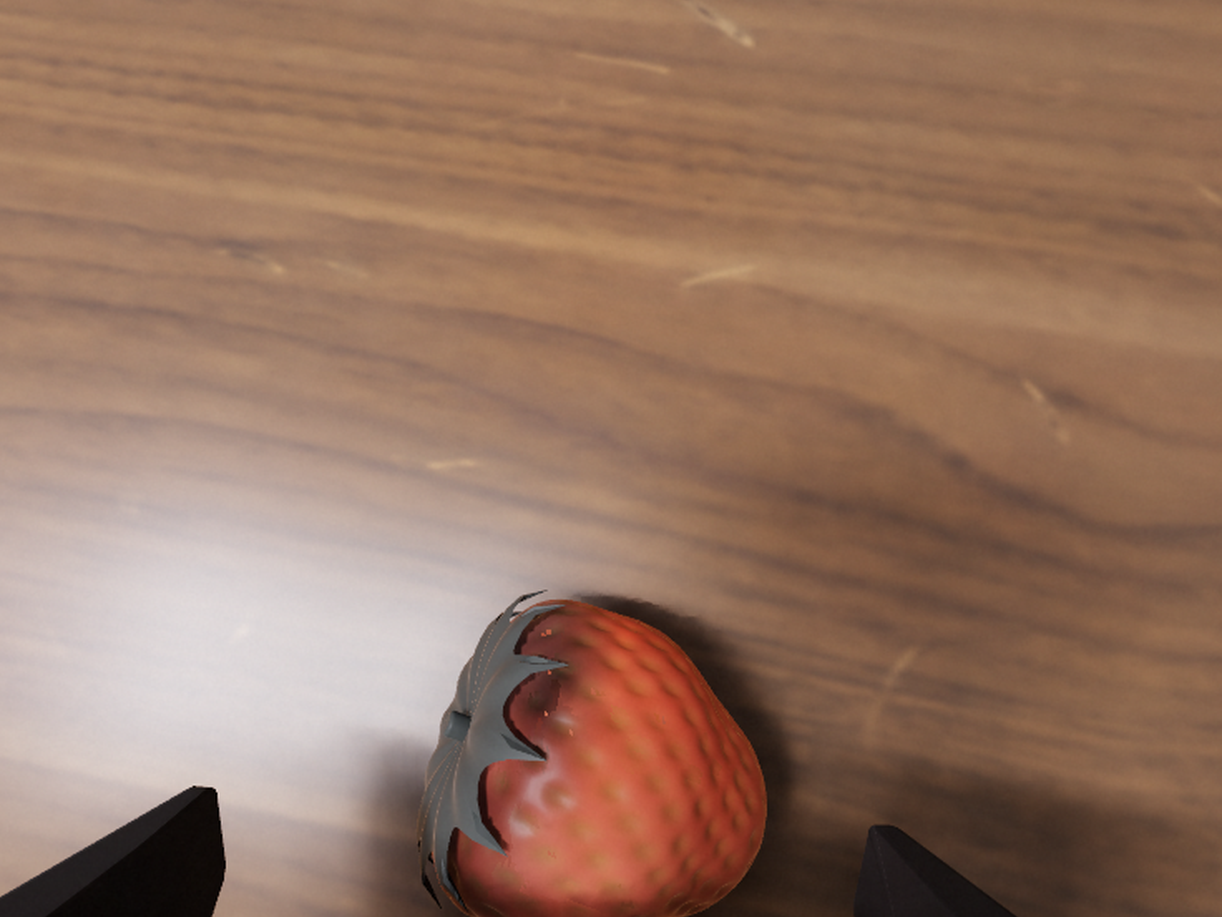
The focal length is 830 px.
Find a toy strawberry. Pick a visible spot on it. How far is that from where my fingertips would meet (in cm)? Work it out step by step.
Where the fingertips would meet: at (538, 845), depth ≈ 10.3 cm
Toy strawberry: at (586, 779), depth ≈ 9.7 cm
Forward = object depth − fingertip depth = 9.7 − 10.3 = -0.6 cm
Right of the fingertips ≈ 0.6 cm
Down from the fingertips ≈ -1.1 cm
Total distance = √(forward² + right² + down²) = √((-0.6)² + 0.6² + (-1.1)²) = 1.4 cm
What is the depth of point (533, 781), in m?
0.10
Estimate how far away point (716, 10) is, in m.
0.16
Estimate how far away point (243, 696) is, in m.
0.14
